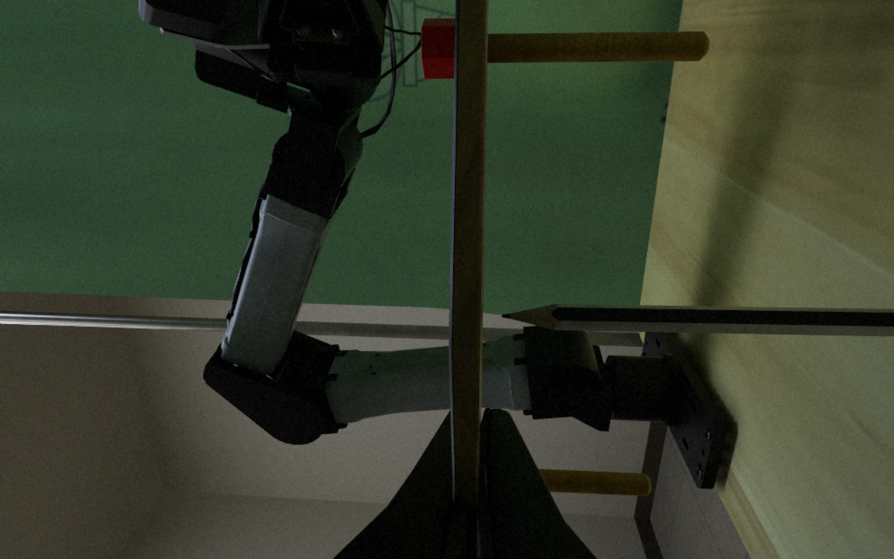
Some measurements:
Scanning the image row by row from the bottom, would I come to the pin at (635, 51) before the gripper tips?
No.
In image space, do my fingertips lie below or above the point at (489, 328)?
In the image, the fingertips are below the point at (489, 328).
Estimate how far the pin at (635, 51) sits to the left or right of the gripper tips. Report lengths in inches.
1.7 inches right to line up with the pin at (635, 51).
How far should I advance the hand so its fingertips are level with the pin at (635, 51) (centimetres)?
Something like 10.2 centimetres.
